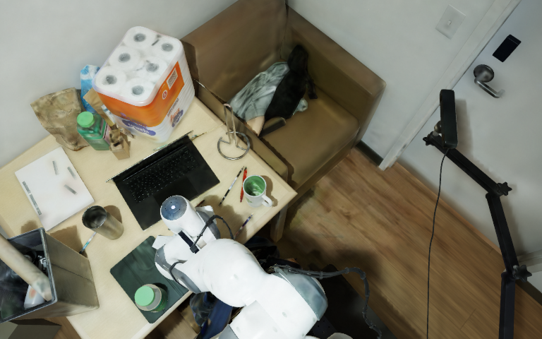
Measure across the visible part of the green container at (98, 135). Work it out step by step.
Physical size ≈ 10.9 cm
Edges: (85, 141), (105, 120)
Size in the image = √((105 − 85)² + (141 − 120)²) = 29 px
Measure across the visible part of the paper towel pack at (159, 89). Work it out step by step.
Physical size ≈ 36.9 cm
Edges: (107, 57), (188, 107)
Size in the image = √((188 − 107)² + (107 − 57)²) = 95 px
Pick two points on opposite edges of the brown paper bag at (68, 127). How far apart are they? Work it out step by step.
Physical size ≈ 24.3 cm
Edges: (51, 93), (80, 150)
Size in the image = √((80 − 51)² + (150 − 93)²) = 64 px
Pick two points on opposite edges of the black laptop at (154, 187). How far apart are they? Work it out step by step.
Physical size ≈ 34.4 cm
Edges: (127, 204), (204, 159)
Size in the image = √((204 − 127)² + (204 − 159)²) = 89 px
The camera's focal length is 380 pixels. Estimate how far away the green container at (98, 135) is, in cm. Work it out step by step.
Depth = focal length × physical size / size in the image = 380 × 10.9 / 29 = 142.8 cm
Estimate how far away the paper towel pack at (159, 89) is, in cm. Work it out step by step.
Depth = focal length × physical size / size in the image = 380 × 36.9 / 95 = 147.6 cm
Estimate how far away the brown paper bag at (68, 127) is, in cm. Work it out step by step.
Depth = focal length × physical size / size in the image = 380 × 24.3 / 64 = 144.3 cm
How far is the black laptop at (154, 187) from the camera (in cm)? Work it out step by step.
Depth = focal length × physical size / size in the image = 380 × 34.4 / 89 = 146.9 cm
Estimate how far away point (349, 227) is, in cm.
224.7
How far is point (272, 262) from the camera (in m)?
1.305
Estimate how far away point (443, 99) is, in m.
0.999
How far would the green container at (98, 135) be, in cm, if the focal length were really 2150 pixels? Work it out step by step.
Depth = focal length × physical size / size in the image = 2150 × 10.9 / 29 = 808.1 cm
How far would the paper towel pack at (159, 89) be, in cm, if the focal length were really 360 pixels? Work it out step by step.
Depth = focal length × physical size / size in the image = 360 × 36.9 / 95 = 139.8 cm
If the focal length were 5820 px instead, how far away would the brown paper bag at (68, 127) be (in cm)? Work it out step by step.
Depth = focal length × physical size / size in the image = 5820 × 24.3 / 64 = 2209.8 cm
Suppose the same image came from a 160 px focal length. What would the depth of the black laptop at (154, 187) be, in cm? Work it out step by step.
Depth = focal length × physical size / size in the image = 160 × 34.4 / 89 = 61.8 cm
